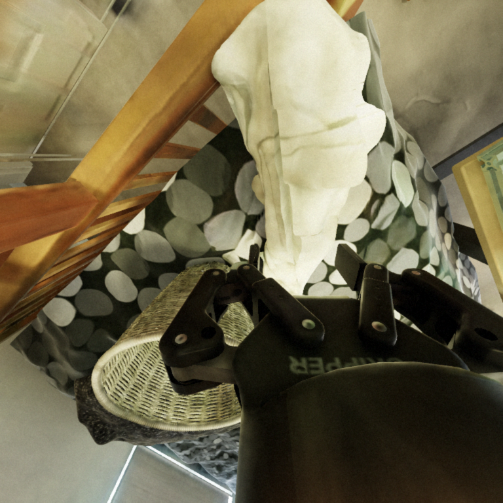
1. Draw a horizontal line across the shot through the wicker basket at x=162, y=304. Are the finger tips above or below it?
The finger tips appear above the wicker basket at x=162, y=304 in the shot.
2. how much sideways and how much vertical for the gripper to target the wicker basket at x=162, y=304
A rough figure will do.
Go 19 cm left and 14 cm down.
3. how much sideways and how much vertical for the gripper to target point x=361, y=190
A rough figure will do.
Go 18 cm right and 1 cm up.
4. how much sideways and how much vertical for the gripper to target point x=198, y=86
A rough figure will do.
Go 11 cm left and 16 cm up.
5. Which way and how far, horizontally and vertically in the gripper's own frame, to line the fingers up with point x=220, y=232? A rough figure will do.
It's 11 cm left and 6 cm down.
